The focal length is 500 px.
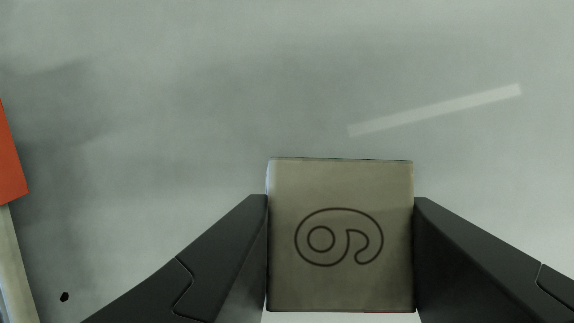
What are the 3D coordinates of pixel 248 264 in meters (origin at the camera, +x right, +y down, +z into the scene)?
(-0.006, 0.016, 0.079)

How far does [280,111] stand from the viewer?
171 millimetres

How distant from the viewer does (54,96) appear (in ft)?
0.566

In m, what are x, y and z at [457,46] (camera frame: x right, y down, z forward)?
(0.059, -0.039, 0.172)

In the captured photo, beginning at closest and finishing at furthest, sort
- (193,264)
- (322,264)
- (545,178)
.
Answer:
(193,264) → (322,264) → (545,178)

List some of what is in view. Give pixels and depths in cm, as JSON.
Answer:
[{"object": "cube", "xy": [368, 223], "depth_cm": 10.0}]

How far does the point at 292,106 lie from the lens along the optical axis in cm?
17.1

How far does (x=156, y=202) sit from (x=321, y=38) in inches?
3.14

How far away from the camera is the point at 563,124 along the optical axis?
0.554 ft

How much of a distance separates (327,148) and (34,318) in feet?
0.330

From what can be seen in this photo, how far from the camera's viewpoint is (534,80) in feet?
0.560

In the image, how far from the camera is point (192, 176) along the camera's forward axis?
0.555 ft

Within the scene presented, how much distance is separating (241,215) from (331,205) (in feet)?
0.061

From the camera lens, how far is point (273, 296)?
9.6 centimetres

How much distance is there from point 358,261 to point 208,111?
0.091m

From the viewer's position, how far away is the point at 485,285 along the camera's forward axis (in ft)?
0.235

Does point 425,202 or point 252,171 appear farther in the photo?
point 252,171

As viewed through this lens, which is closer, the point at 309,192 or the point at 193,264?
the point at 193,264
